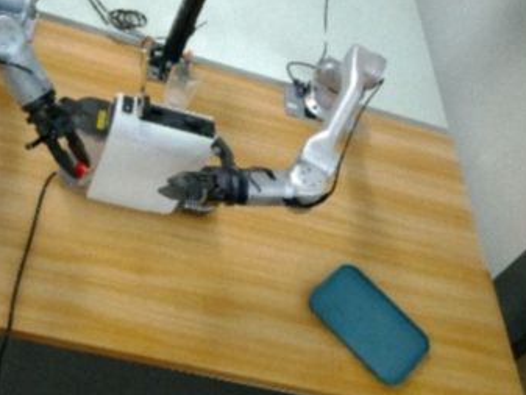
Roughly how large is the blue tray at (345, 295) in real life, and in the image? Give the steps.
Physical size ≈ 23.7 cm
Edge pixels: (325, 279), (414, 368)
Size in the image = √((414 - 325)² + (368 - 279)²) = 126 px
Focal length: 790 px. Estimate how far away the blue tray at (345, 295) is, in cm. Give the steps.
Distance = focal length · physical size / size in the image = 790 · 23.7 / 126 = 148.6 cm
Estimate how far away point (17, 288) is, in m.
1.336
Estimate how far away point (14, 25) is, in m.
1.223
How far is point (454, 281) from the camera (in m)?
1.719
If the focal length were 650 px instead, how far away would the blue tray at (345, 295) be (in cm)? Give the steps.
Distance = focal length · physical size / size in the image = 650 · 23.7 / 126 = 122.3 cm
